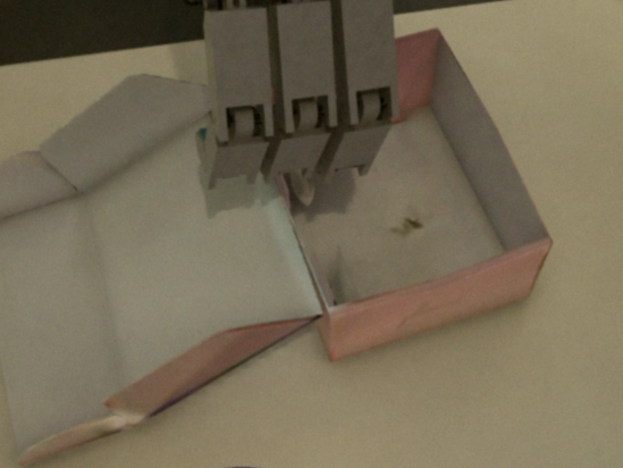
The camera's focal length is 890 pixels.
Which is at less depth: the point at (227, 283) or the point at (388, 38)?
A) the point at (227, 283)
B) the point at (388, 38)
B
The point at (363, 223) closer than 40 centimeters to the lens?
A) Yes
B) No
B
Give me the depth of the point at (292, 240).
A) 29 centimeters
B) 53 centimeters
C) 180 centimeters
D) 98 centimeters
B
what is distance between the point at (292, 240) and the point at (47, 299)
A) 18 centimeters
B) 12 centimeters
A
